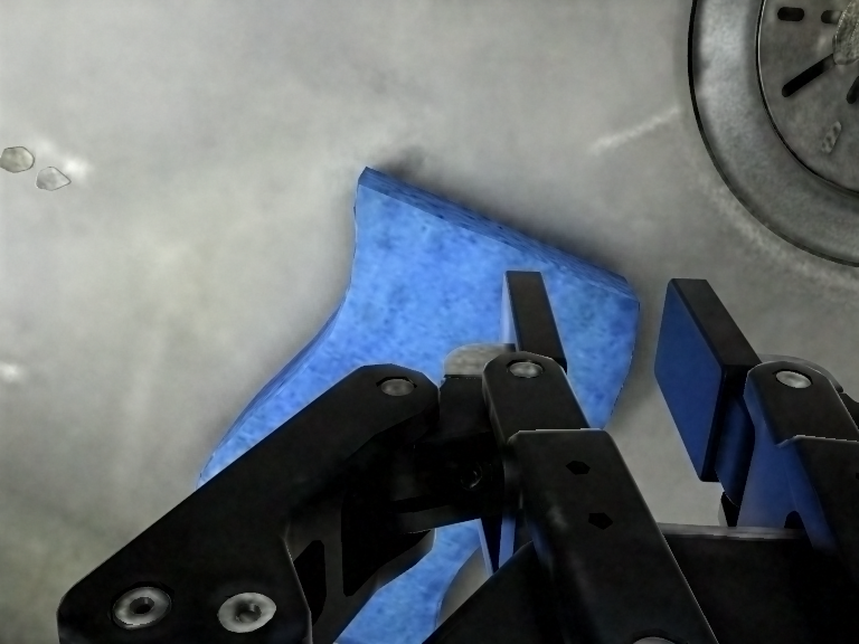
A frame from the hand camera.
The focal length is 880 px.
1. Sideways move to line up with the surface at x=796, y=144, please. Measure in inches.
right: 2.2 inches
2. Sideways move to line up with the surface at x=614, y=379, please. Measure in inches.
right: 0.4 inches
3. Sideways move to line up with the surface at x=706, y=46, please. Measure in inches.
right: 1.2 inches
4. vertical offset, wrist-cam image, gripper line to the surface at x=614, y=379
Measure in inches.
down: 1.0 inches
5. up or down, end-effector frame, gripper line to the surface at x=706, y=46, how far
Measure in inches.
up: 1.7 inches
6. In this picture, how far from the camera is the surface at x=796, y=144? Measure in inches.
approximately 8.5 inches
